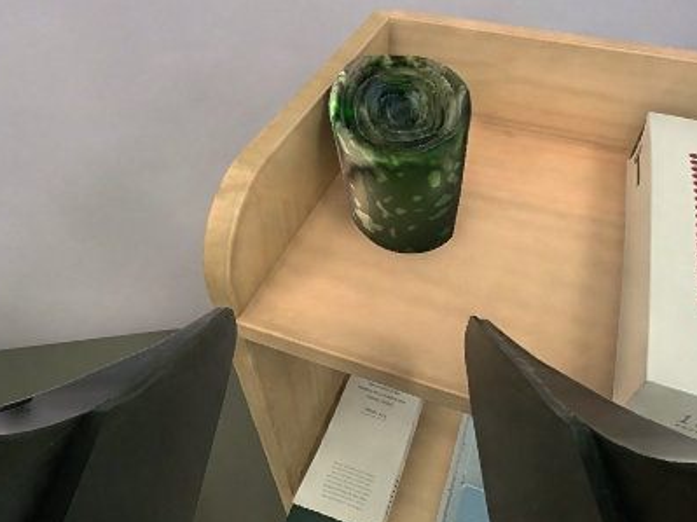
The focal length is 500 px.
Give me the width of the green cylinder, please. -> 2 in
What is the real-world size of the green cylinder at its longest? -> 4 in
